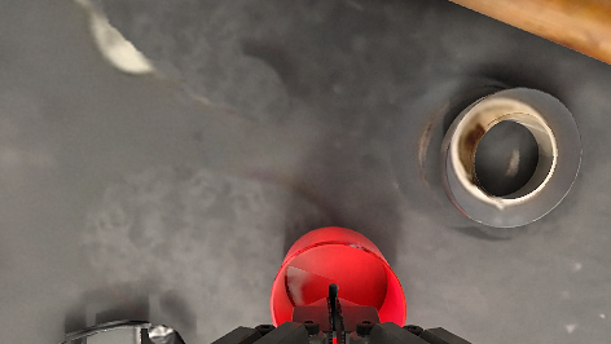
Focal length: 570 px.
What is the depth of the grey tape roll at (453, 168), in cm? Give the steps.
Real span ≈ 6.2 cm
Opposite edges: (458, 209), (564, 103)
Span in the image = √((564 - 458)² + (209 - 103)²) = 150 px
Depth = focal length × real span / span in the image = 570 × 6.2 / 150 = 23.6 cm
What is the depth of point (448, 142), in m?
0.250
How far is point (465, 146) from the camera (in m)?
0.249
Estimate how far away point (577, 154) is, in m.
0.247
